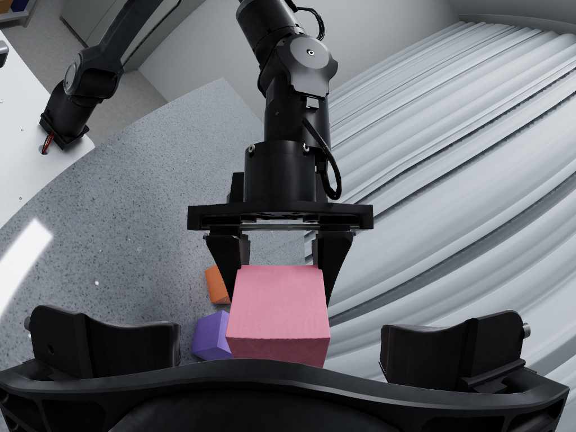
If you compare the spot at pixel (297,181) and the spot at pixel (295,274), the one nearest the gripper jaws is the spot at pixel (295,274).
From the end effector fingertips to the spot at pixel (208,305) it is three hundred forty-three millimetres.
